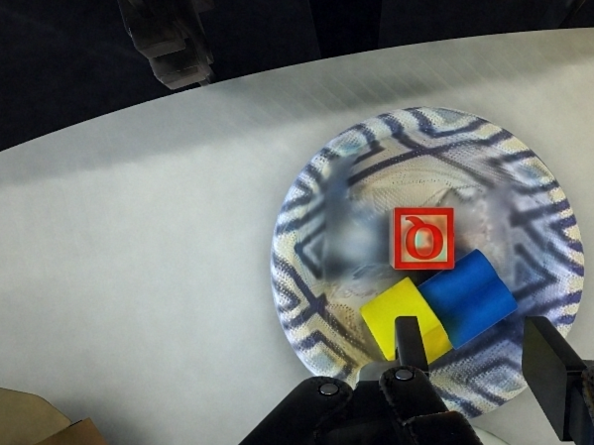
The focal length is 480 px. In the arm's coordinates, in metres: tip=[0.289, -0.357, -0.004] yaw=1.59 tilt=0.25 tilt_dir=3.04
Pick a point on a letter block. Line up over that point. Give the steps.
Letter block: at (408, 250)
Going straight down, the gripper lands at: (435, 309)
Gap right in the picture: about -0.013 m
Gap up in the picture: about 0.028 m
Picture right, in the arm's axes = (cos(yaw), sin(yaw)) = (cos(1.59), sin(1.59)) = (-0.019, 1.000)
Picture up, in the arm's axes = (-sin(yaw), cos(yaw)) = (-1.000, -0.019)
Move = gap right * picture right + gap up * picture up = -0.013 * (-0.019, 1.000) + 0.028 * (-1.000, -0.019) = (-0.028, -0.014) m
Target = tip + move = (0.289, -0.357) + (-0.028, -0.014) = (0.261, -0.371) m
Length of the move = sqrt((-0.028)^2 + (-0.014)^2) = 0.031 m
Lined up already (within 0.02 m)? 0.031 >= 0.02, so no
